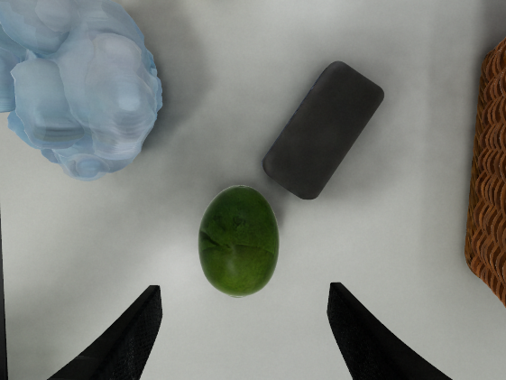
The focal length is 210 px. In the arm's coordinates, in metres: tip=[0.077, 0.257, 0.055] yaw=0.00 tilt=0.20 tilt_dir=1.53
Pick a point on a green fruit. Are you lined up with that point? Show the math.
Green fruit: at (239, 255)
Where the gripper would land: (245, 273)
Offset right in the image ≈ -0.004 m
Offset up in the image ≈ 0.012 m
Image right, in the arm's axes = (cos(yaw), sin(yaw)) = (cos(0.00), sin(0.00)) = (1.000, 0.000)
Image up, in the arm's axes = (-sin(yaw), cos(yaw)) = (0.000, 1.000)
Move = offset right × image right + offset up × image up = -0.004 × (1.000, 0.000) + 0.012 × (0.000, 1.000) = (-0.004, 0.012) m
Target = tip + move = (0.077, 0.257) + (-0.004, 0.012) = (0.073, 0.269) m
Length of the move = √((-0.004)² + 0.012²) = 0.013 m
Lined up (within 0.02 m)? 0.013 < 0.02, so yes
